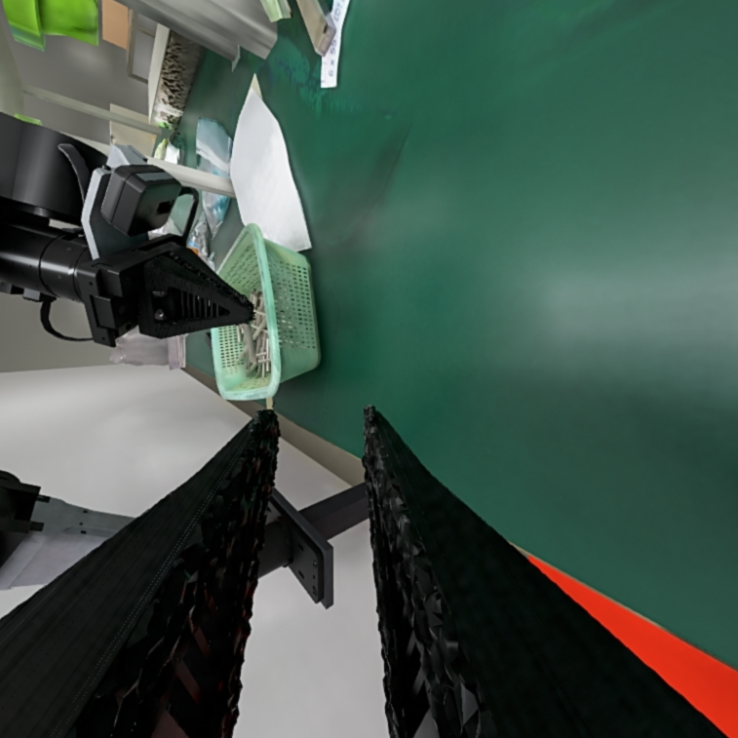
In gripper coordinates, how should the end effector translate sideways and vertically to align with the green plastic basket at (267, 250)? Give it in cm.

7.9 cm left, 2.4 cm down

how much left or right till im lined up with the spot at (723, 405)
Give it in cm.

18.8 cm right

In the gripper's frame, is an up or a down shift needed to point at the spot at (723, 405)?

down

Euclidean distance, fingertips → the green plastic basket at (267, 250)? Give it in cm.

32.3 cm

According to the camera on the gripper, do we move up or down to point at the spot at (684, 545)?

down

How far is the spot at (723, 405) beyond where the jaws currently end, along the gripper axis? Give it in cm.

3.3 cm

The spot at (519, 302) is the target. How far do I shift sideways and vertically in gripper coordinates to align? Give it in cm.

13.5 cm right, 1.4 cm down

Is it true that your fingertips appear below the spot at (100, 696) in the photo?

no

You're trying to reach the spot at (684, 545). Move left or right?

right

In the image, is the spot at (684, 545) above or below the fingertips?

below

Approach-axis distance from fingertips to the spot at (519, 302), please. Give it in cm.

12.3 cm

